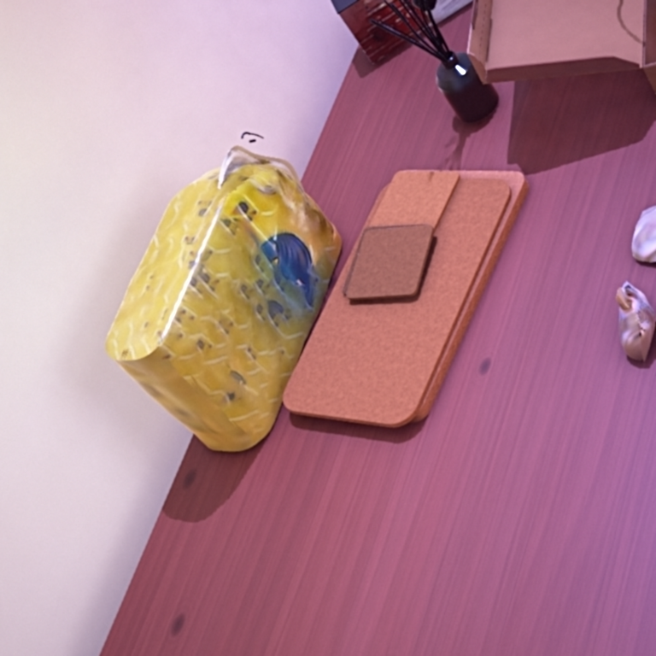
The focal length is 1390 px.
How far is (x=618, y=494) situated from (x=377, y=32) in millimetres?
899

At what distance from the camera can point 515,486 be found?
1.524m

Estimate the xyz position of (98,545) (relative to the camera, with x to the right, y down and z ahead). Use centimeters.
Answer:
(-29.7, 28.1, 179.7)

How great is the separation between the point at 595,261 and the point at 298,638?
22.10 inches

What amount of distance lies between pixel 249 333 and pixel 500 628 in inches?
19.91

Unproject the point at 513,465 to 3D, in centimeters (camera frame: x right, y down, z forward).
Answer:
(20.6, 15.2, 154.2)

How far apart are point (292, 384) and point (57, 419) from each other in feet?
0.977

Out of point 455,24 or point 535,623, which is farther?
point 455,24

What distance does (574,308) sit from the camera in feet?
5.339

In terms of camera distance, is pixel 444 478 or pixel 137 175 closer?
pixel 444 478

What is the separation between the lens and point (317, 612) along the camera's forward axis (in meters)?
1.561

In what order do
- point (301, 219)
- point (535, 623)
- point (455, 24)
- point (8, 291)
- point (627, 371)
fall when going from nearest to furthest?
point (535, 623) < point (627, 371) < point (8, 291) < point (301, 219) < point (455, 24)

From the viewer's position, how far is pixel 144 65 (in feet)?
6.150

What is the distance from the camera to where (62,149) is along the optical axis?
1.752m

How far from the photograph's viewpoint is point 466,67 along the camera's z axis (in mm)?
1853

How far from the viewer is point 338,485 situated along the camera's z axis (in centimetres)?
165.4

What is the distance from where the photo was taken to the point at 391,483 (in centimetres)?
161.5

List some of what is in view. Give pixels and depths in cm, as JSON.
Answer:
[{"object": "cork coaster", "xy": [377, 259], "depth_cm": 178.5}, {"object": "reed diffuser", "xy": [477, 107], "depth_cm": 188.4}]
